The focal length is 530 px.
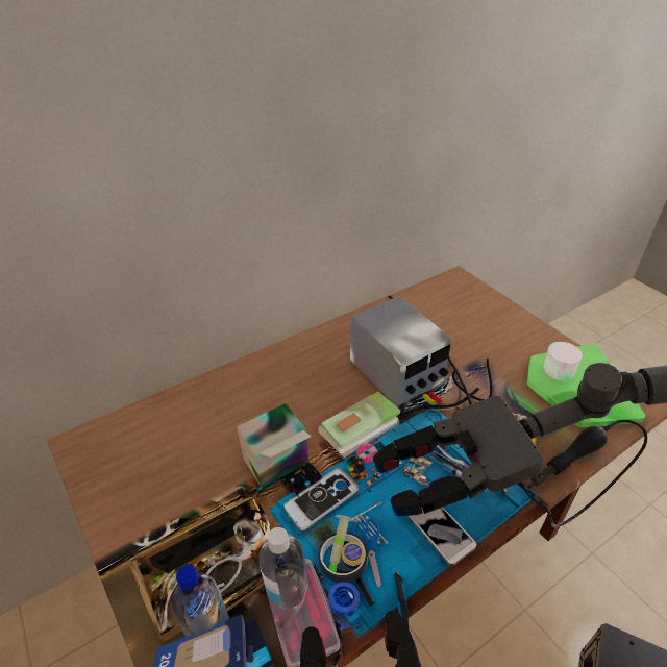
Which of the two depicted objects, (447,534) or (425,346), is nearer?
(447,534)

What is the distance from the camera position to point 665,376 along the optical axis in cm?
99.9

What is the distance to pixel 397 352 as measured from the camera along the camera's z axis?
4.004ft

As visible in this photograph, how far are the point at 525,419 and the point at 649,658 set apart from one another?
24.99 inches

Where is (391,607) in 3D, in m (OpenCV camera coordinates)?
(0.103, 0.486, 0.936)

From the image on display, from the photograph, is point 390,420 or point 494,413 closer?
point 494,413

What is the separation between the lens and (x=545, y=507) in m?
1.07

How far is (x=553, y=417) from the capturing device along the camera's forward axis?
104.7cm

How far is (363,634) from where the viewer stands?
902mm

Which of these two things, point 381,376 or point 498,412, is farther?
point 381,376

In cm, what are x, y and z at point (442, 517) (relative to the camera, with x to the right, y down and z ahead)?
(21.8, 36.8, 105.6)

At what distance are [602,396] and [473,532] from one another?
0.36m

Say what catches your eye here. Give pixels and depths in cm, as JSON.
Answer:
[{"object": "grey power supply", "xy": [383, 339], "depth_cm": 125.7}, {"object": "clear bottle", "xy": [200, 599], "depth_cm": 77.3}]

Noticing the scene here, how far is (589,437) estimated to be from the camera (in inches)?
45.63

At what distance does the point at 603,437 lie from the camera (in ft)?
3.81

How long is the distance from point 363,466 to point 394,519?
0.14 m

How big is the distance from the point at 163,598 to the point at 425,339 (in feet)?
2.50

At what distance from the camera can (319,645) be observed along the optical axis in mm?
767
